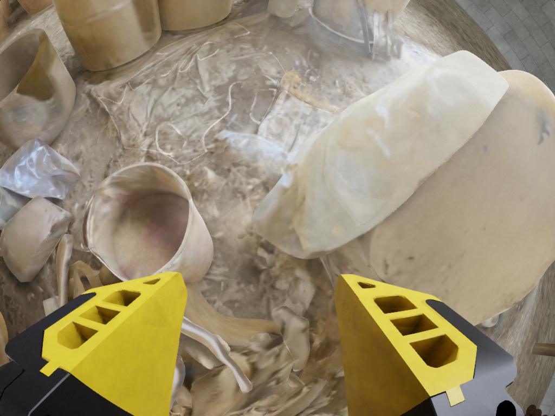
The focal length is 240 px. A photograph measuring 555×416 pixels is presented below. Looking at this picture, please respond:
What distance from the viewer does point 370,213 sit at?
0.294 metres

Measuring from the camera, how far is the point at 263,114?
54.3cm

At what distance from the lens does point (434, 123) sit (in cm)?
21.0

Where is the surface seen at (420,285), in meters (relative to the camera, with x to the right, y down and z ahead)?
(0.210, 0.113, 0.294)

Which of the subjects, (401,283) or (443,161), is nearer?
(443,161)

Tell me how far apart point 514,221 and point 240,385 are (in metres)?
0.433

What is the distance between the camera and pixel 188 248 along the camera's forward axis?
265 millimetres

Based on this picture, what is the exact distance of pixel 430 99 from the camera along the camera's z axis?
0.722ft

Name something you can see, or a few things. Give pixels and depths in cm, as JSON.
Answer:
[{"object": "beige-grey block", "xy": [29, 255], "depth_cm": 28.2}, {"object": "off-white cup", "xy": [147, 232], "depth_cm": 31.9}, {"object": "clear plastic bag", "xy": [17, 172], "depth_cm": 27.3}, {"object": "crumpled flat sheet", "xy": [210, 79], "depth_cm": 55.1}, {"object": "pale plastic sheet", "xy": [371, 151], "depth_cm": 28.5}, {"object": "curved pale strip", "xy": [195, 331], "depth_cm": 20.0}]

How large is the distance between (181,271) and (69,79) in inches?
23.20

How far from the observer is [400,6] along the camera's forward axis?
502 millimetres

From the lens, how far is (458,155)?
0.265 metres

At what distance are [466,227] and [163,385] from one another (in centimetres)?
36.8

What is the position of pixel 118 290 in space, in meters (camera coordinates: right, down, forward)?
(-0.053, 0.028, 0.064)

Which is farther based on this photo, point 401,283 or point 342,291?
point 401,283

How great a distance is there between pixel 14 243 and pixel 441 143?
2.352 feet

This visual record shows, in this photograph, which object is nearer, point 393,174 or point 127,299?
point 127,299

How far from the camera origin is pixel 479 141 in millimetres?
252
